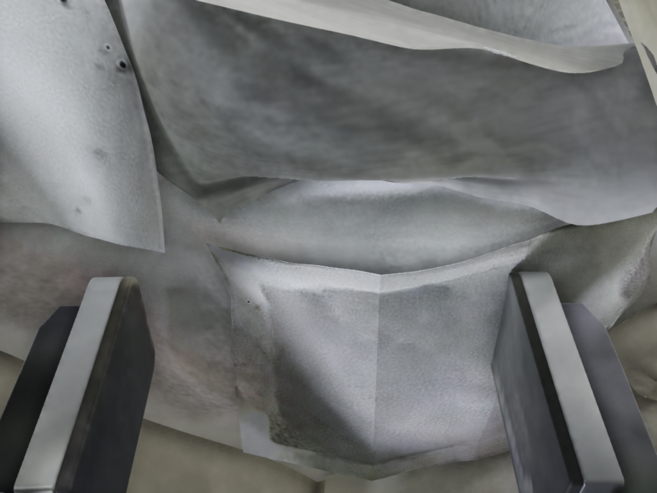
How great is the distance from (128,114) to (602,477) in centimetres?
7.1

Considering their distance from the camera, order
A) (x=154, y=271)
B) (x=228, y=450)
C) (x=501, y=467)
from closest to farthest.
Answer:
1. (x=154, y=271)
2. (x=501, y=467)
3. (x=228, y=450)

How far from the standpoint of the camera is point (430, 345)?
110 mm

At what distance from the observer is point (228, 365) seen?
127 millimetres

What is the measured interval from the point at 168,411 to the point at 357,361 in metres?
0.054

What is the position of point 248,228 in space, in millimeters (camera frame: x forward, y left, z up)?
(104, 12, 3)

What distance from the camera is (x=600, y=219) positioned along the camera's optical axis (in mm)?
79

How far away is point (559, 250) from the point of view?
107 mm

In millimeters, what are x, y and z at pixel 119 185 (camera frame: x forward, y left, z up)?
(86, 26, 8)

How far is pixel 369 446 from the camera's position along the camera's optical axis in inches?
5.13

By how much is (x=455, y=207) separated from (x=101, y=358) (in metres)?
0.055

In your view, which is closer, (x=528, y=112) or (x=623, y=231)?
(x=528, y=112)

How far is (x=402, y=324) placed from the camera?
10.6 cm

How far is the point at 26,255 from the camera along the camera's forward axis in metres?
0.111

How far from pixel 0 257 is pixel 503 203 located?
8.1 centimetres

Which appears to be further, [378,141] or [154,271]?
[154,271]

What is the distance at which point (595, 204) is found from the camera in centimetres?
7.7
